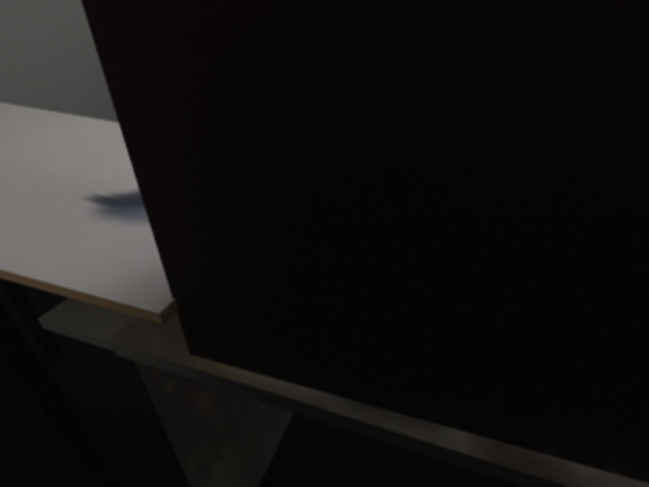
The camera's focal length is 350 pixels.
(1) Which is closer to where the photo was taken from, the point at (189, 427) or the point at (26, 426)?
Solution: The point at (189, 427) is nearer.
(2) Which is closer to the camera if you compare the point at (87, 437) and the point at (117, 376)?
Solution: The point at (87, 437) is closest.
(3) How far does the camera sit from the point at (405, 486) (centimeters)?
Solution: I'd say 96.4 cm.
(4) Depth reading at the point at (186, 427) (centimeters)?
Solution: It's about 59.6 cm away.
(5) Work out how far the point at (441, 474) is from the camera's viewpoint. Answer in centimeters.
Solution: It's about 98.3 cm away.
